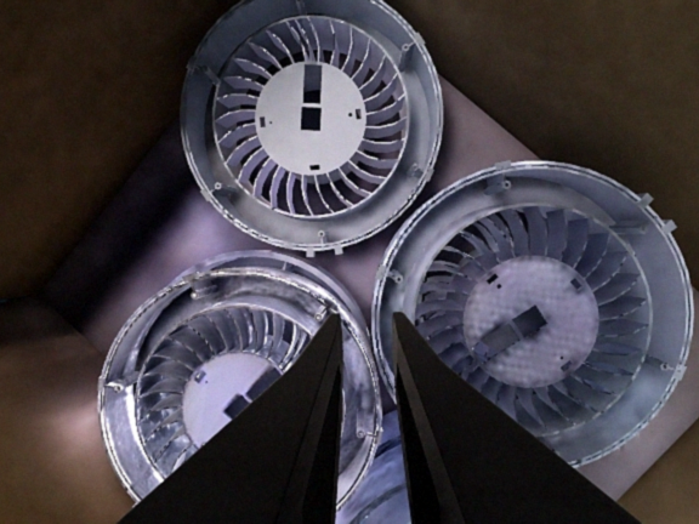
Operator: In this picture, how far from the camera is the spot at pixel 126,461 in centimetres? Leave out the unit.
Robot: 22.7
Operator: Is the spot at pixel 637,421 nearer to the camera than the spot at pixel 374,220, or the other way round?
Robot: spot at pixel 637,421
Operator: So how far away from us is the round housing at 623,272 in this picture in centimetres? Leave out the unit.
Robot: 20.0
